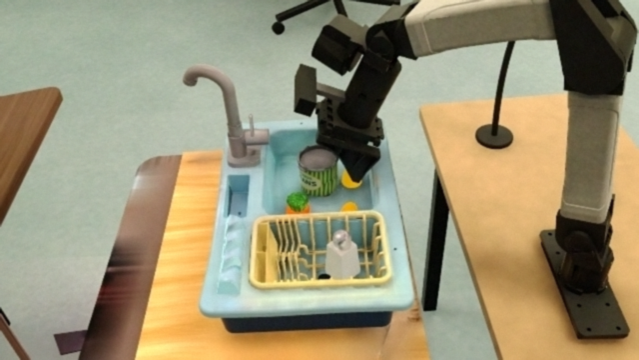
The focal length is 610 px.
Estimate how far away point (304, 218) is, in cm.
86.9
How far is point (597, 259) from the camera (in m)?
0.824
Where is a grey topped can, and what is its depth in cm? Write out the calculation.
Location: (318, 184)
Opposite edges: (300, 183), (338, 178)
Size in pixels = sqrt((338 - 300)**2 + (183 - 178)**2) = 38 px
Real size ~ 6.1 cm
Distance = focal length * real size / size in pixels = 610 * 6.1 / 38 = 97.9 cm
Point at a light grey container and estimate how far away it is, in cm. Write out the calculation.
Location: (344, 249)
Opposite edges: (326, 255), (358, 255)
Size in pixels = 358 - 326 = 32 px
Real size ~ 4.3 cm
Distance = focal length * real size / size in pixels = 610 * 4.3 / 32 = 82.0 cm
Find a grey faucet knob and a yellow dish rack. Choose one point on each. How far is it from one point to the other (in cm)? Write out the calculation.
Grey faucet knob: pixel (250, 140), depth ~ 94.6 cm
Yellow dish rack: pixel (262, 233), depth ~ 87.5 cm
Gap in the image plane ~ 13.9 cm
Depth gap = 94.6 - 87.5 = 7.1 cm
Distance = sqrt(gap in the image plane**2 + depth gap**2) = sqrt(13.9**2 + 7.1**2) = 15.6 cm
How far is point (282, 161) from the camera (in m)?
1.059
